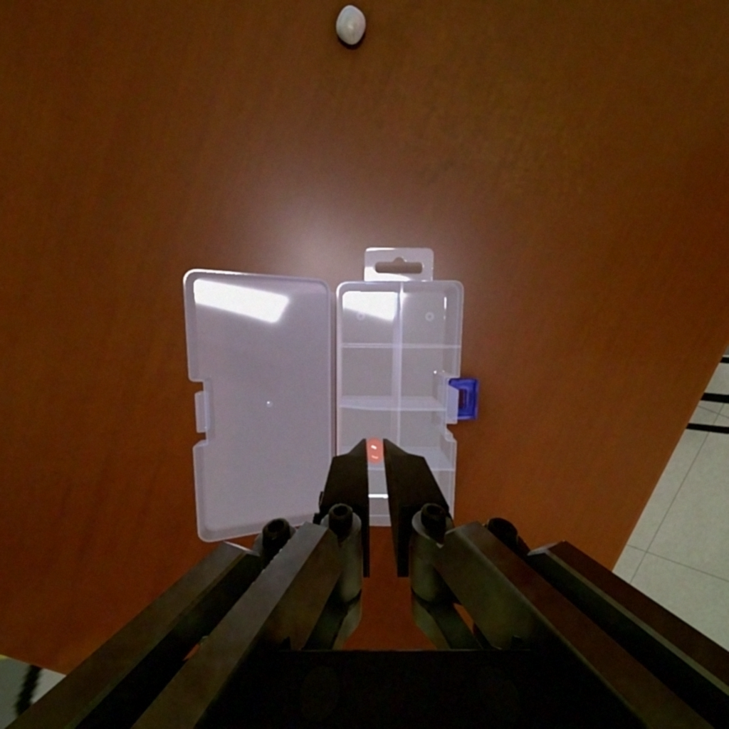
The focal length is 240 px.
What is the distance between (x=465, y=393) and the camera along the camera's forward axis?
15.3 cm

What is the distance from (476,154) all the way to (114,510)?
32.4 centimetres

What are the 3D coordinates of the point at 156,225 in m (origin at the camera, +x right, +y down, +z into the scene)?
(-0.126, -0.084, 0.147)

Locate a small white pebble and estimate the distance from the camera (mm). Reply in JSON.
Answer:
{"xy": [352, 21], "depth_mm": 130}

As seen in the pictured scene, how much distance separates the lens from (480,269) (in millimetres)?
149

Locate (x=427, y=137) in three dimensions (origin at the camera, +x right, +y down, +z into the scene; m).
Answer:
(0.037, -0.133, 0.142)

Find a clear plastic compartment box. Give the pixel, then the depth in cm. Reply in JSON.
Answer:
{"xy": [263, 437], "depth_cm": 13.4}

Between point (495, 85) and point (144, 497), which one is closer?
point (495, 85)

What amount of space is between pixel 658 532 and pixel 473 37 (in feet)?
5.28

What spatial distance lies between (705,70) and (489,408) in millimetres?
228

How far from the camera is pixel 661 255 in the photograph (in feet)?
0.49

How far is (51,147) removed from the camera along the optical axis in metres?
0.14

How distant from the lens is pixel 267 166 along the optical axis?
0.471ft

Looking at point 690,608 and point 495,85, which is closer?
point 495,85

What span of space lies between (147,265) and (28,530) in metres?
0.20

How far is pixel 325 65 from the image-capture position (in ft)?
0.46

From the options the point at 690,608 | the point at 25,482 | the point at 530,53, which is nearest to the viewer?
the point at 530,53

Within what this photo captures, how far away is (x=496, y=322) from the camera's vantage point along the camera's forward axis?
152mm

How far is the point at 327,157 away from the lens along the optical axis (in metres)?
0.14
